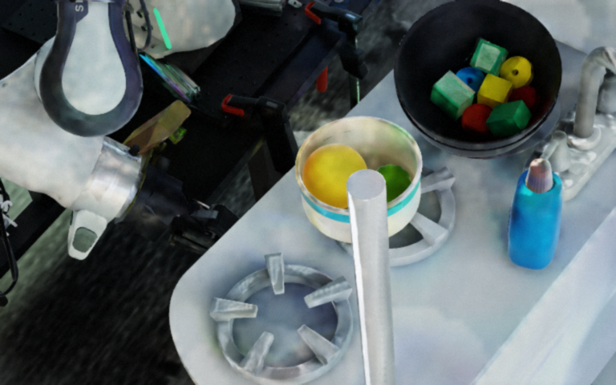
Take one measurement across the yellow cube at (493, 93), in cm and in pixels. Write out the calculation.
Actual span ≈ 3.2 cm
Opposite edges: (489, 106), (500, 77)
Span in the image = sqrt((500 - 489)^2 + (106 - 77)^2) = 31 px
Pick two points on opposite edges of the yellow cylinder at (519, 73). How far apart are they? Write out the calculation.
Actual span ≈ 3.6 cm
Opposite edges: (506, 60), (529, 83)
Span in the image = sqrt((529 - 506)^2 + (83 - 60)^2) = 33 px
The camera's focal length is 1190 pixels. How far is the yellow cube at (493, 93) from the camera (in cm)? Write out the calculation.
Depth = focal length * actual span / span in the image = 1190 * 3.2 / 31 = 122.8 cm
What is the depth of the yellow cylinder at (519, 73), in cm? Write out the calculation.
Depth = focal length * actual span / span in the image = 1190 * 3.6 / 33 = 129.8 cm
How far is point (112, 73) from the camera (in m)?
1.141
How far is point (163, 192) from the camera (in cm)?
127.5
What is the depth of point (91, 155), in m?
1.237
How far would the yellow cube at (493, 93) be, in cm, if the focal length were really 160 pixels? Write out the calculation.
Depth = focal length * actual span / span in the image = 160 * 3.2 / 31 = 16.5 cm
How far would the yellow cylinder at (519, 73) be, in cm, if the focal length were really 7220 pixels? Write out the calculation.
Depth = focal length * actual span / span in the image = 7220 * 3.6 / 33 = 787.6 cm
